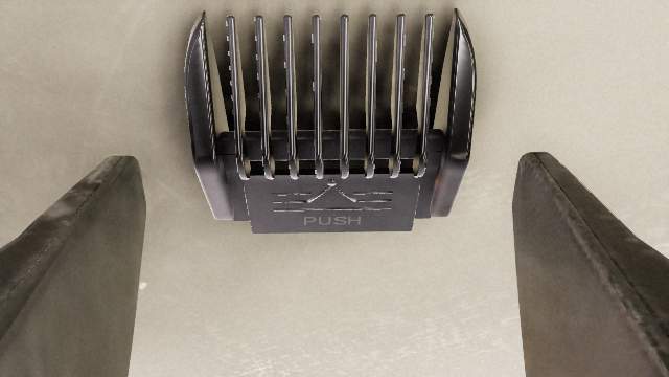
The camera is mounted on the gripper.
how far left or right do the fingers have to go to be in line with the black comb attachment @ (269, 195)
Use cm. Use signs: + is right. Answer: -1.1
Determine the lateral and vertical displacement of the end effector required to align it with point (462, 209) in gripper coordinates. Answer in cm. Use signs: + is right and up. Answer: [3.0, -1.3]
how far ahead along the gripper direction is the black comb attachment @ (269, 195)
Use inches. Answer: 0.4
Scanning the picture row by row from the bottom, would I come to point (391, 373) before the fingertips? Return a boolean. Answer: true
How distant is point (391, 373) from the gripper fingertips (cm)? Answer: 11.4
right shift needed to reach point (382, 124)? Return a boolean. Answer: true
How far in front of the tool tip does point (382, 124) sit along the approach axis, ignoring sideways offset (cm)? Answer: 1.8
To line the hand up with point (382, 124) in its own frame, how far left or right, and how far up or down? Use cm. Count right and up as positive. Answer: [1.0, 1.2]
